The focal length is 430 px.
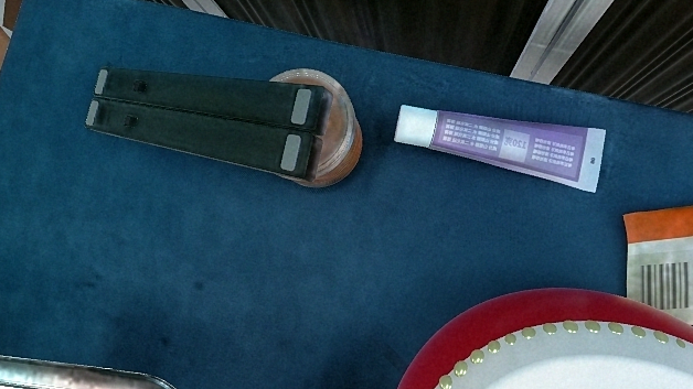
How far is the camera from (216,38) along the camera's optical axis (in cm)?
41.2

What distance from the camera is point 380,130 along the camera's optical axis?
1.228 feet

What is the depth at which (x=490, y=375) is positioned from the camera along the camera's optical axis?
22.4cm

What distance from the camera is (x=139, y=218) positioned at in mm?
402

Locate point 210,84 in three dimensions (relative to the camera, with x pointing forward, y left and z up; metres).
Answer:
(0.329, 0.104, 0.084)

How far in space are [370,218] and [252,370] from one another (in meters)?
0.168

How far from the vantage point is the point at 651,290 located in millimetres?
318

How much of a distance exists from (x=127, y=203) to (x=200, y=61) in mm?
153

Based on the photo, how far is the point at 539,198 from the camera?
0.346 meters

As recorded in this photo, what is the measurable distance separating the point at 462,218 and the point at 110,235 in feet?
1.071

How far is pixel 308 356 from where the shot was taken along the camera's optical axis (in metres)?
0.360

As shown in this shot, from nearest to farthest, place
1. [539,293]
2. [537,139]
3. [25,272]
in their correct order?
[539,293]
[537,139]
[25,272]

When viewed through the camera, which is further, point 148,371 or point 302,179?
point 148,371

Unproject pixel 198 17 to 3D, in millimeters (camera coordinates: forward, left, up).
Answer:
(418, 144, 172)

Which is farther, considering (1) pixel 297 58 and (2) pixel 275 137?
(1) pixel 297 58

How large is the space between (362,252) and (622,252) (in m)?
0.199

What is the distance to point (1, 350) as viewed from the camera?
16.14 inches
